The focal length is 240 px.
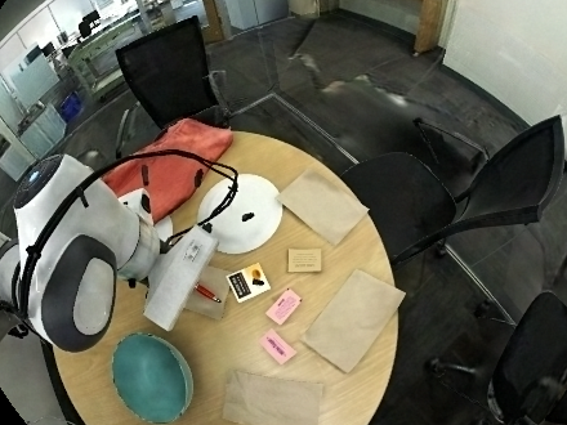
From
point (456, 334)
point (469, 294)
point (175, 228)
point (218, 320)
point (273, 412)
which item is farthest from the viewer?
point (469, 294)

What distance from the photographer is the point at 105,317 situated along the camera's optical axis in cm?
16.8

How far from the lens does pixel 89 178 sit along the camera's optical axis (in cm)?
13.5

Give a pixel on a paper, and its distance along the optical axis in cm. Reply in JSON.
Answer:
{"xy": [263, 402], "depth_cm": 33.2}

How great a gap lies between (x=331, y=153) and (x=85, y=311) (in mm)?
1470

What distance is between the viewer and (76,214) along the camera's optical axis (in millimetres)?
157

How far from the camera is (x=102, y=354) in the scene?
388 millimetres

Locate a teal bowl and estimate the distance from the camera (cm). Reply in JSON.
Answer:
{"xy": [161, 384], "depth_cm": 35.3}

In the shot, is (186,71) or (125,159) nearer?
(125,159)

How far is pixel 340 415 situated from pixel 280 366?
0.140 metres

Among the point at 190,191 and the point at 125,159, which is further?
the point at 190,191

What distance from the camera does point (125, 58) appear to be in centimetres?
84.6

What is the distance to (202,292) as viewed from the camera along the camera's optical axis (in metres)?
0.421

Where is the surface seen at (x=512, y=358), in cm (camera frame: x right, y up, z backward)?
(72.9, -50.1, -43.7)

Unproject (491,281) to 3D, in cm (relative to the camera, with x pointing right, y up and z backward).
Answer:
(111.8, -40.0, -94.6)

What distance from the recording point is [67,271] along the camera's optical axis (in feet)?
0.455

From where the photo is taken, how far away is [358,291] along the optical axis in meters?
0.404

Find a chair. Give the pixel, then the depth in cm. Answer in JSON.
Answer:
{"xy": [530, 349], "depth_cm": 41.7}

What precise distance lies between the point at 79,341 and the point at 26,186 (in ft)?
0.455

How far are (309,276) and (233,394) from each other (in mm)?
264
